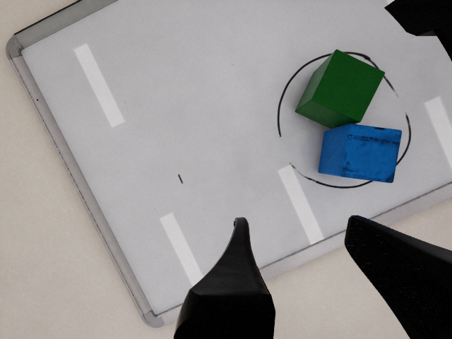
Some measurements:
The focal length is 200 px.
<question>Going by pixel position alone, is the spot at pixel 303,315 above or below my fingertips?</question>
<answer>Below.</answer>
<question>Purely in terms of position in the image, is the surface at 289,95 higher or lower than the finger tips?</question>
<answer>Higher.</answer>
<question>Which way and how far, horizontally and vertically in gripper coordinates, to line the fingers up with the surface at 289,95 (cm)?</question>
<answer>3.3 cm right / 8.2 cm up.</answer>
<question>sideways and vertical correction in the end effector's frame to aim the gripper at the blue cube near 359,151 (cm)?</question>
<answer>7.9 cm right / 3.2 cm up.</answer>
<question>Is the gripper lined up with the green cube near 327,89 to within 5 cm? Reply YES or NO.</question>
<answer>NO.</answer>
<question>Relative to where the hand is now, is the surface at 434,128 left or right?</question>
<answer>Right.</answer>
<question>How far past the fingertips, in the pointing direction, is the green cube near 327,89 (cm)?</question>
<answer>Approximately 8.2 cm.</answer>
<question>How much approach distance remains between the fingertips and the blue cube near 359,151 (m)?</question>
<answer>Approximately 0.068 m.</answer>
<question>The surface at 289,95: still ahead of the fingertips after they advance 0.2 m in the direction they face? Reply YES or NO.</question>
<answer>NO.</answer>
